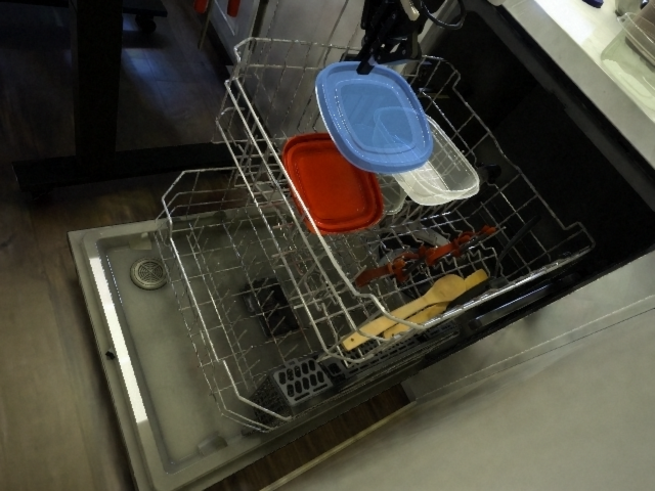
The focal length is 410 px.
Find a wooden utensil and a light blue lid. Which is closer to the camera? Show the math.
Wooden utensil: pixel (448, 283), depth: about 76.4 cm
Light blue lid: pixel (390, 113), depth: about 59.7 cm
Comparison: 59.7 < 76.4
Closer to the camera: light blue lid
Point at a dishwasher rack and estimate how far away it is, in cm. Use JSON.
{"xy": [171, 225], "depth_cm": 76.0}
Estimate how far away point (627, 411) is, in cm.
26.3
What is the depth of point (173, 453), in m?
0.763
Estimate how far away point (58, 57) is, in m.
1.368
